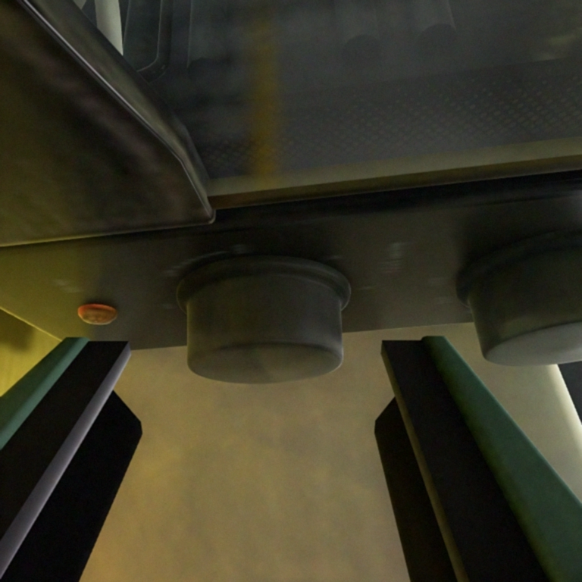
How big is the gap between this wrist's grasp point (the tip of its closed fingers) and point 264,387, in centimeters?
5.6

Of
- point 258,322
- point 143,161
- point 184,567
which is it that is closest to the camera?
point 143,161

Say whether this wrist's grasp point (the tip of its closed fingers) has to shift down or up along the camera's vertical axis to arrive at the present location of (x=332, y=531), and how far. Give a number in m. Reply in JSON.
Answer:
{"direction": "down", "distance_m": 0.044}

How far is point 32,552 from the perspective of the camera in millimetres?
62

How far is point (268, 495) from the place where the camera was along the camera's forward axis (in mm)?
129

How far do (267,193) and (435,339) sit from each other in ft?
0.13

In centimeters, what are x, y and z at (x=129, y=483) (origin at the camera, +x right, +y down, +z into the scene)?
(-4.5, 5.4, 13.5)

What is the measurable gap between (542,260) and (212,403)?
0.330 feet

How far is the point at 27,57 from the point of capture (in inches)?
1.87

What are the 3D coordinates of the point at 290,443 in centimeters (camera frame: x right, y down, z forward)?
(0.0, 4.4, 13.8)

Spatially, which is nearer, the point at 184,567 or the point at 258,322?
the point at 258,322

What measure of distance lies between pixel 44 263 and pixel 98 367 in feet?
0.08

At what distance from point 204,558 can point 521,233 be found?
0.11 metres

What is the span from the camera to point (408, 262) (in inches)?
3.84

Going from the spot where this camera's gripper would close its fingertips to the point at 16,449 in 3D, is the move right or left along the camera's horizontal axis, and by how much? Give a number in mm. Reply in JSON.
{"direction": "left", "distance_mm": 29}

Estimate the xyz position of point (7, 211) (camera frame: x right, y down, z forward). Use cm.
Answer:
(-4.2, -1.2, 7.2)

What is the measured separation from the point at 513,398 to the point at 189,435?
96 millimetres

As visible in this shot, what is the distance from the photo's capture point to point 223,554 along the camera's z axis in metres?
0.12

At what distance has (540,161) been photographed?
0.07 metres

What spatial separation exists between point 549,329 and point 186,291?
0.232ft

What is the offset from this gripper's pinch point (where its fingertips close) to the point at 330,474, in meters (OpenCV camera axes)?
(0.017, 0.032, 0.036)

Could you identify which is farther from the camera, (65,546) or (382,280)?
(382,280)

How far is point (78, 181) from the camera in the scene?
6.6 centimetres

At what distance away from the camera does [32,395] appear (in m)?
0.07

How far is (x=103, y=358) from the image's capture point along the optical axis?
8.3 cm

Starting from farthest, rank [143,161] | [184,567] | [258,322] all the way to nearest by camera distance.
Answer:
[184,567]
[258,322]
[143,161]

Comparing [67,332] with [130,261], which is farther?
[67,332]
